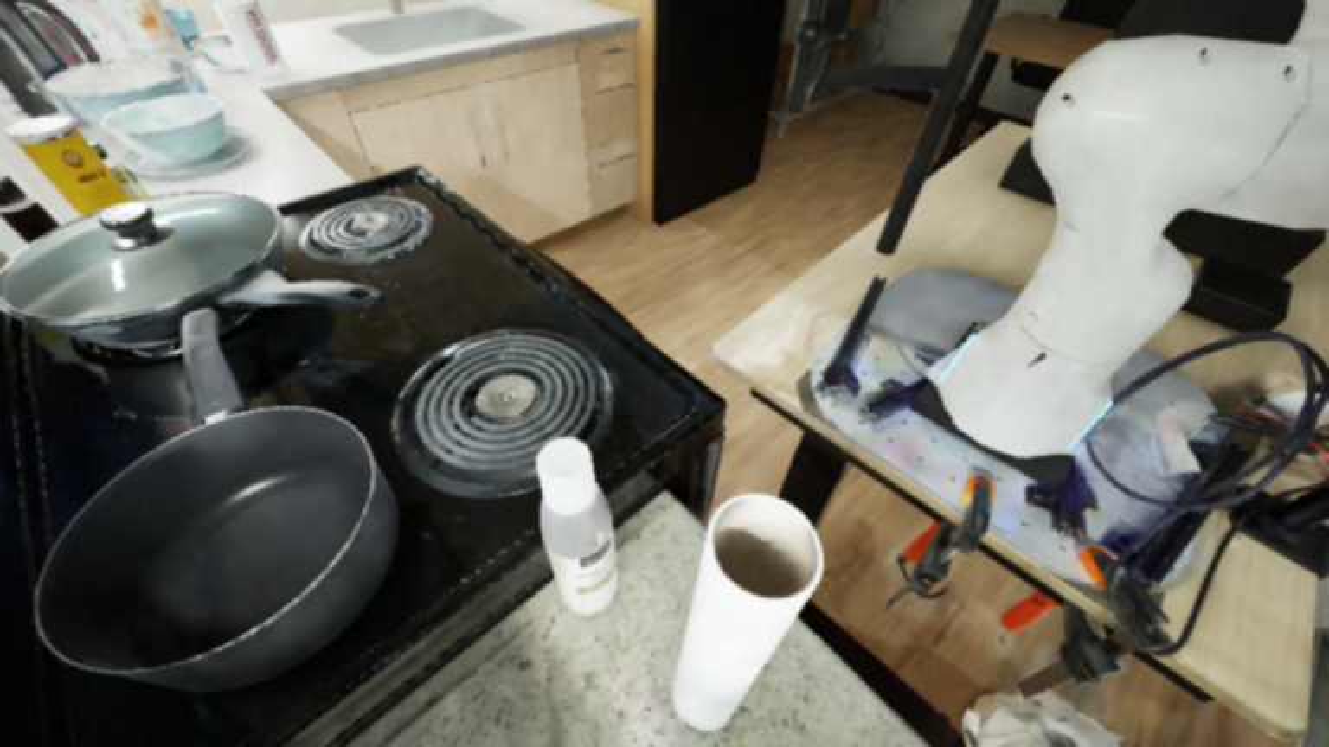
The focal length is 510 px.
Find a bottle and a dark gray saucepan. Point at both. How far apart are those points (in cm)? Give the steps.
Bottle: at (577, 580), depth ≈ 39.1 cm
Dark gray saucepan: at (187, 587), depth ≈ 39.4 cm
Difference in the image plane ≈ 30.4 cm
Depth difference = 39.4 - 39.1 = 0.3 cm
Distance = √(difference in the image plane² + depth difference²) = √(30.4² + 0.3²) = 30.4 cm
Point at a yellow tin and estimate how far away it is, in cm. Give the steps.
Pixel: (59, 134)
Opposite edges: (50, 181), (90, 145)
Size in the image = √((90 - 50)² + (181 - 145)²) = 54 px
Real size ≈ 7.2 cm
Distance from the camera = focal length · real size / size in the image = 510 · 7.2 / 54 = 68.0 cm
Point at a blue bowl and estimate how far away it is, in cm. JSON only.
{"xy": [97, 87], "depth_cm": 109.7}
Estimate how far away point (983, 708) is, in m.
0.982
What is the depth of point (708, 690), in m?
0.307
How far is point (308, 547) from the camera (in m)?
0.419
